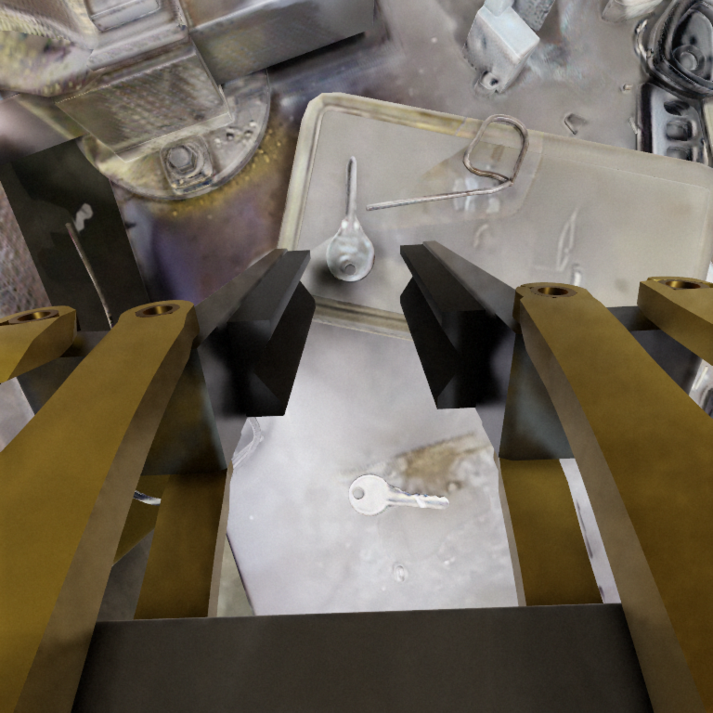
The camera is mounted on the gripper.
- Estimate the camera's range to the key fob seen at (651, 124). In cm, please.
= 20.3
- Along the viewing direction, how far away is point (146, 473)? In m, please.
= 0.063
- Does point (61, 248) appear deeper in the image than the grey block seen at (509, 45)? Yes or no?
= Yes
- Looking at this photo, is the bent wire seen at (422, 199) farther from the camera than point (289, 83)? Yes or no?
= No
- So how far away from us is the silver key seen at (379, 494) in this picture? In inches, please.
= 8.1
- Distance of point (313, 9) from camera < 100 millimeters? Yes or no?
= No
